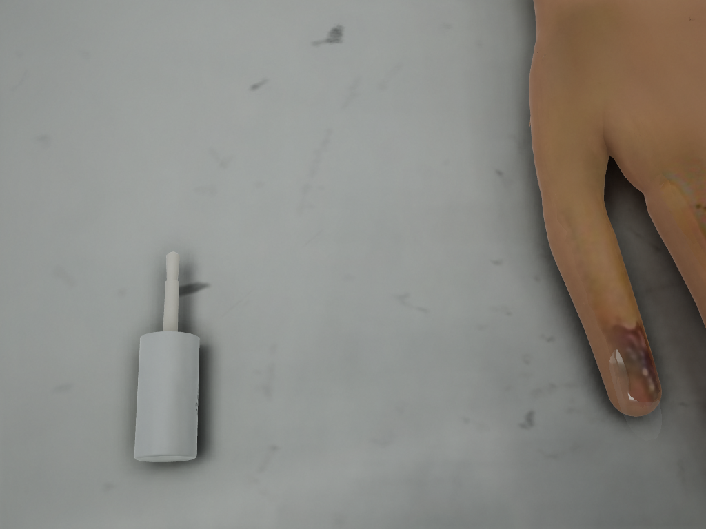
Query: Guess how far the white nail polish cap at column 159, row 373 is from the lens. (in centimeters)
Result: About 19.6 cm.
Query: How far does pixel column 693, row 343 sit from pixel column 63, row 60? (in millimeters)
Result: About 209 mm.
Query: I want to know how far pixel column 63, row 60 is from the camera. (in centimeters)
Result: About 25.2 cm.
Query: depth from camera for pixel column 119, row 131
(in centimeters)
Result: About 24.1 cm.
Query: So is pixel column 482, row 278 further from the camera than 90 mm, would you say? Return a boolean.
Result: True
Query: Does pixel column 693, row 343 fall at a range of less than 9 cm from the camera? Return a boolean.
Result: False
